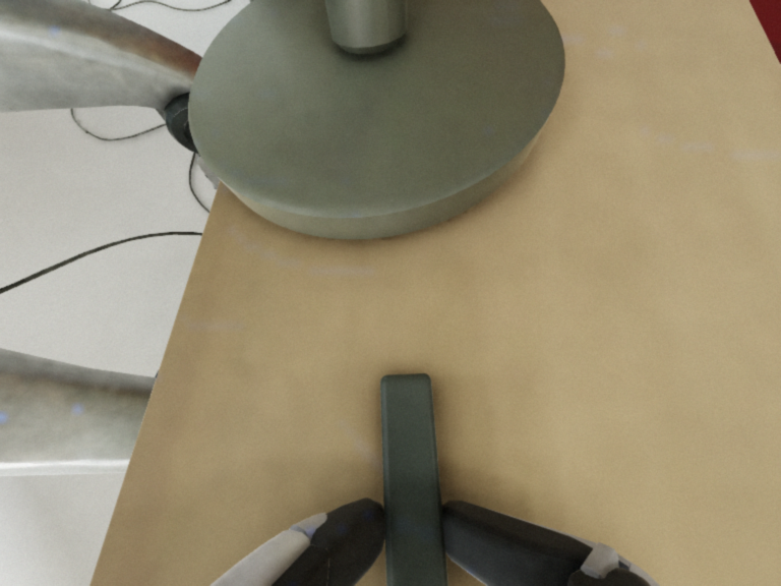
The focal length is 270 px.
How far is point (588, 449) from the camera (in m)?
0.108
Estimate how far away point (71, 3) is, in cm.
25.7
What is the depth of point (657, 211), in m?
0.136
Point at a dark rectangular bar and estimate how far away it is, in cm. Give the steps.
Position in the image: (418, 492)
Endpoints: (383, 481), (440, 479)
Size in pixels = √((440 − 383)² + (481 − 479)²) = 57 px
Real size ≈ 2.0 cm
Distance = focal length × real size / size in pixels = 270 × 2.0 / 57 = 9.5 cm
